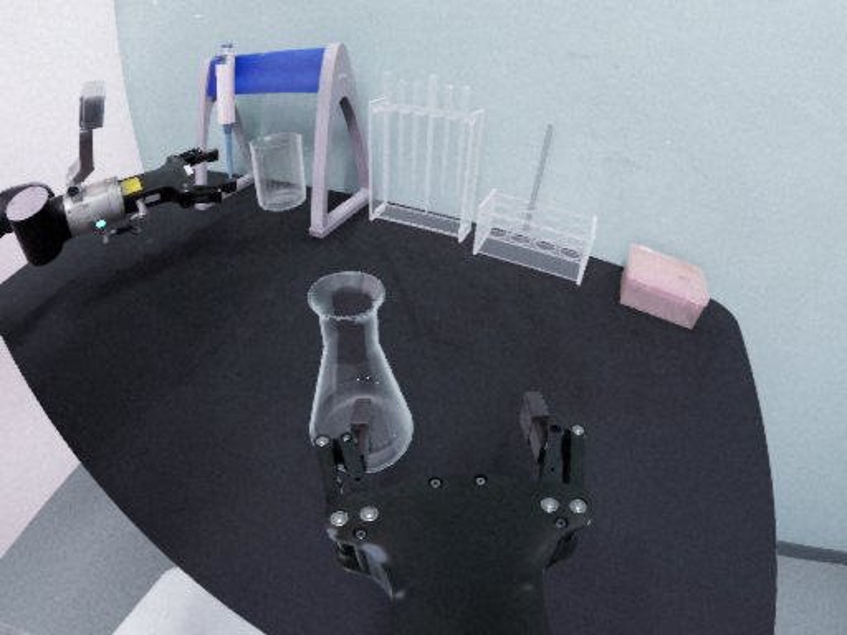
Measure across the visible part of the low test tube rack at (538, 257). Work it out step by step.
Physical span ≈ 15.8 cm
Opposite edges: (476, 218), (590, 250)
Span in pixels = √((590 - 476)² + (250 - 218)²) = 118 px
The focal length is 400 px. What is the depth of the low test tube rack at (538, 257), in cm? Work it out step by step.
Distance from the camera = focal length × physical span / span in pixels = 400 × 15.8 / 118 = 53.6 cm
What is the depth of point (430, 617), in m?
0.09
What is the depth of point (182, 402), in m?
0.33
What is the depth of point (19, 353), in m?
0.34
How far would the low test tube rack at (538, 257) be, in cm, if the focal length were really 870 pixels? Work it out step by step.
Distance from the camera = focal length × physical span / span in pixels = 870 × 15.8 / 118 = 116.5 cm
